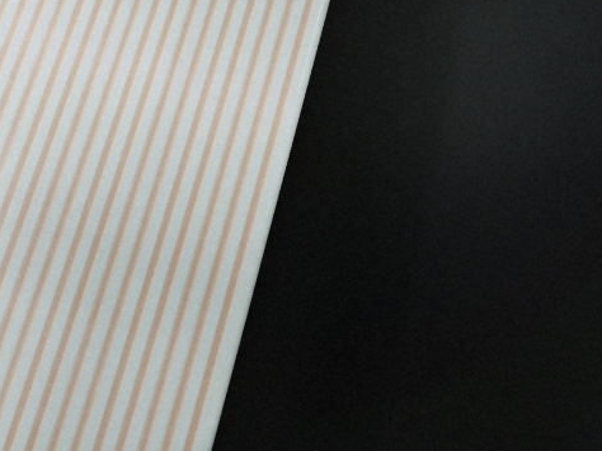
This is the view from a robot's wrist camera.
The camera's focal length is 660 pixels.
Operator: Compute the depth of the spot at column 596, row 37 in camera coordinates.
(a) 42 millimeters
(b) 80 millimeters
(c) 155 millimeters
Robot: (c) 155 millimeters
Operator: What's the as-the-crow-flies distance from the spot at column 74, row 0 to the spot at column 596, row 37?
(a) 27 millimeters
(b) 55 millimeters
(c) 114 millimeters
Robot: (c) 114 millimeters
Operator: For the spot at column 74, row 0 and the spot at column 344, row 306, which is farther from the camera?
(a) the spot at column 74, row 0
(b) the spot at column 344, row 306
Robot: (b) the spot at column 344, row 306
